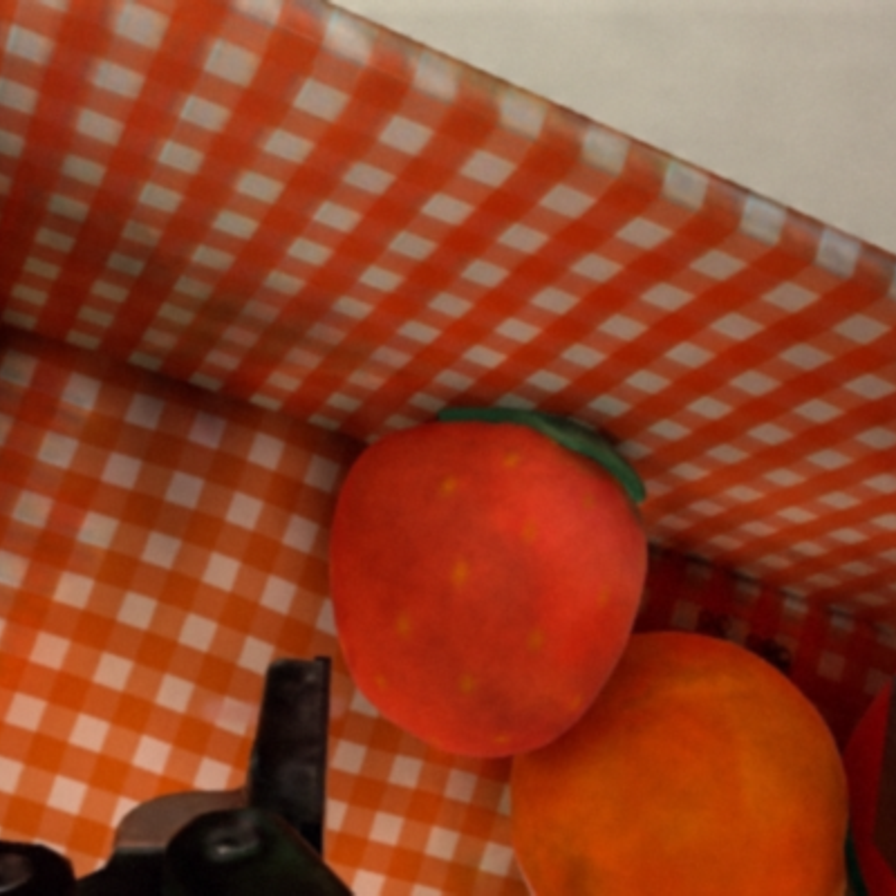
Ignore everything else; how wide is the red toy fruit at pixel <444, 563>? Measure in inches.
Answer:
1.8 inches
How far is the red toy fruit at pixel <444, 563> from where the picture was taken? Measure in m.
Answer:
0.199 metres
